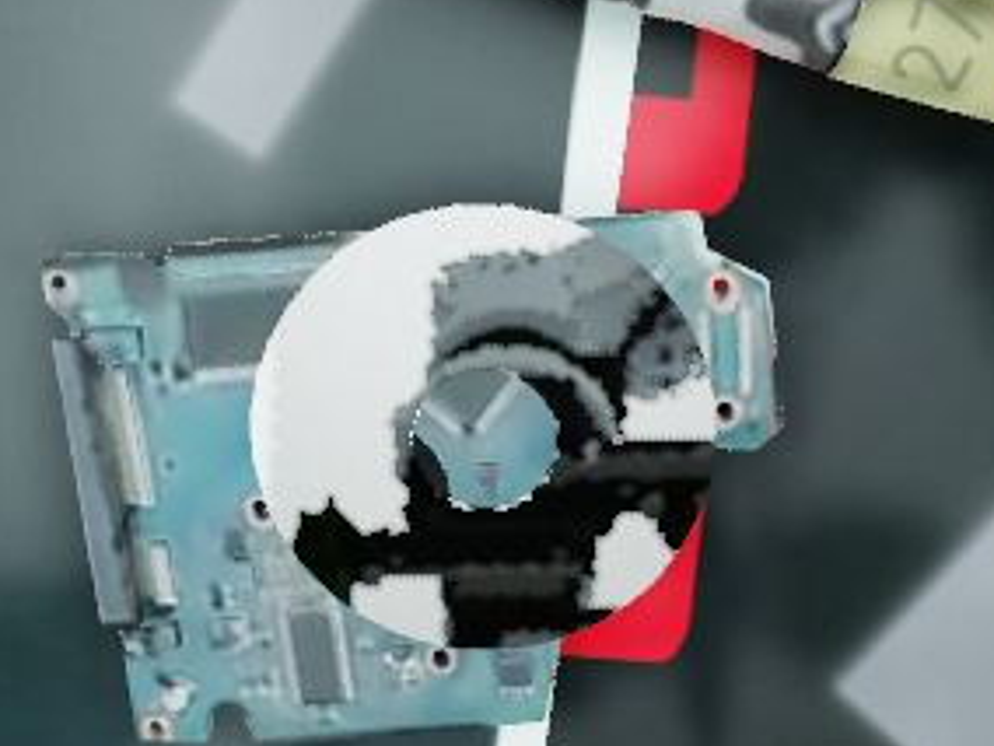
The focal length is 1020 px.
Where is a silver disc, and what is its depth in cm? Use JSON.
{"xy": [390, 292], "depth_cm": 13.6}
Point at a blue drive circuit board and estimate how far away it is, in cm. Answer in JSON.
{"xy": [176, 558], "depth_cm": 14.7}
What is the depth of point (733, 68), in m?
0.133
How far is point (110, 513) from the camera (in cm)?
14.3
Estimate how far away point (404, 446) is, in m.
0.142
